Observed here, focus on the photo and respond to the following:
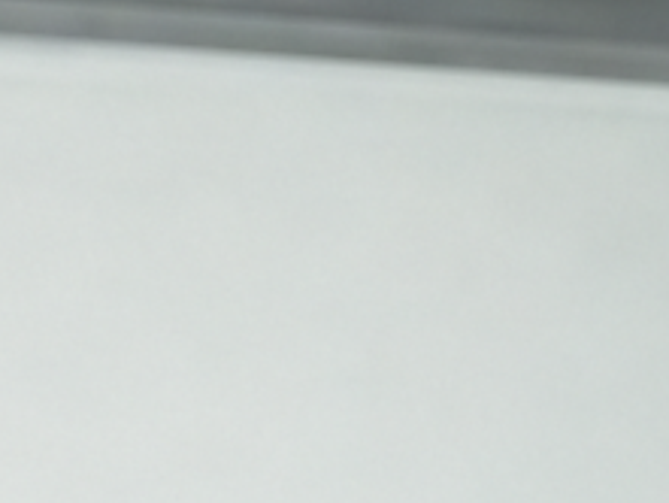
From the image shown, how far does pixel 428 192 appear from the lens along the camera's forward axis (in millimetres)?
276

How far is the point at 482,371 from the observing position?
0.285 metres

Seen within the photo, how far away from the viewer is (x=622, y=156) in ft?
0.904

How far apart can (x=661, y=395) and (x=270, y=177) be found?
5.7 centimetres

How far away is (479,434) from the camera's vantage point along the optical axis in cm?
28.8

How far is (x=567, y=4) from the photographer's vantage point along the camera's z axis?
0.268 m

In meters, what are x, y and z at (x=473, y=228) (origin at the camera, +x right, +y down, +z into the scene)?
(0.017, -0.003, 0.278)

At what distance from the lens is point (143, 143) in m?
0.271

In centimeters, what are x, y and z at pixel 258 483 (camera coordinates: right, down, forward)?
(-1.0, 2.9, 28.9)

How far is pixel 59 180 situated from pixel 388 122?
0.130ft

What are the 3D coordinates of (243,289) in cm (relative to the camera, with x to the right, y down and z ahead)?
(-1.1, 0.5, 27.9)

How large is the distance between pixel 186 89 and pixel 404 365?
44 millimetres

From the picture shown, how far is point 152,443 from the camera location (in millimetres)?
286

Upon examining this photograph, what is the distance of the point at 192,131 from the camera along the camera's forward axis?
0.271m

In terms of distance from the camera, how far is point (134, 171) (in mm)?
272
